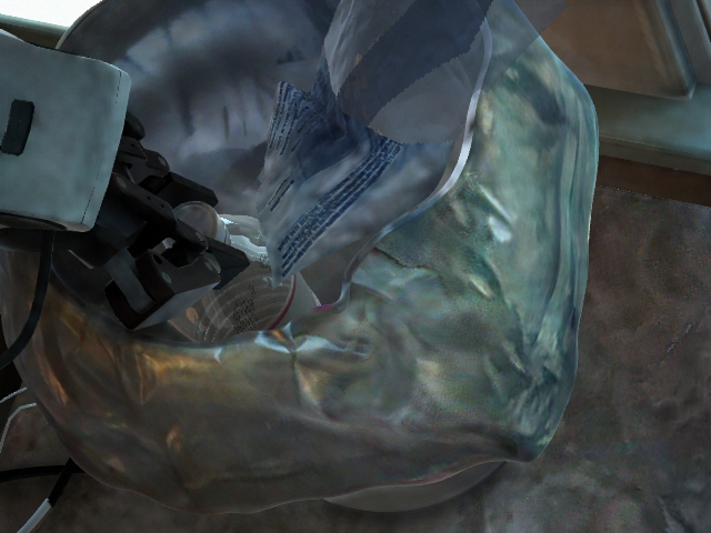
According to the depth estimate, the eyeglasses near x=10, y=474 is 1440 millimetres from the camera.
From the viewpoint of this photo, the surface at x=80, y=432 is 1226 millimetres away.
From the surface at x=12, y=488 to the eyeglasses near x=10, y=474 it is 23 millimetres.
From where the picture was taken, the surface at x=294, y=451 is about 1198 millimetres away.
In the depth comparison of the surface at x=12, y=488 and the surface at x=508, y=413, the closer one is the surface at x=508, y=413.
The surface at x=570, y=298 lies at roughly 1196 millimetres from the camera.
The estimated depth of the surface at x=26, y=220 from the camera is 1043 millimetres.
